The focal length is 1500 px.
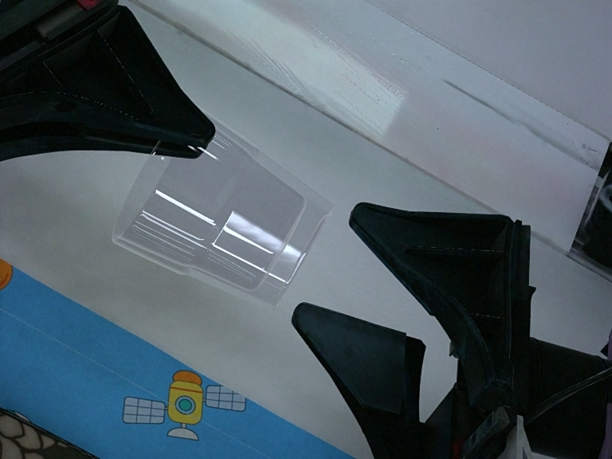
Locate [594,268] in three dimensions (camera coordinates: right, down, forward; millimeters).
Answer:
(207, 28, 1080)

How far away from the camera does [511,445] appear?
72.0 centimetres

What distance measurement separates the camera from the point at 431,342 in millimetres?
990

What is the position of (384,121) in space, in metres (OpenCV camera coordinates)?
(0.057, -0.078, 1.092)

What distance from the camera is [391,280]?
1.01 meters

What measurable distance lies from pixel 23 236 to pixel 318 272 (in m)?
0.19

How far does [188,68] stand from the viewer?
106.0 cm

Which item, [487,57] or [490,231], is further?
[487,57]

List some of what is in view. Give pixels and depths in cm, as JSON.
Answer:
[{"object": "clear drinking cup", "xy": [260, 214], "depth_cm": 74.9}]

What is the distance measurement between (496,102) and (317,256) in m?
0.23

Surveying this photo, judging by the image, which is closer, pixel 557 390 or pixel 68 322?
pixel 557 390

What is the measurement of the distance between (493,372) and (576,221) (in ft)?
1.36

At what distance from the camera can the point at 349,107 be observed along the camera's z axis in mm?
1089

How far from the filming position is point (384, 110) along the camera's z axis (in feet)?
3.60

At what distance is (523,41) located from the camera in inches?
46.79

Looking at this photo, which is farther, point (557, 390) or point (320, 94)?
point (320, 94)

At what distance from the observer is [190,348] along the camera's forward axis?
0.93 metres

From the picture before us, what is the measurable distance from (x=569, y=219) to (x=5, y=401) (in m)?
0.44
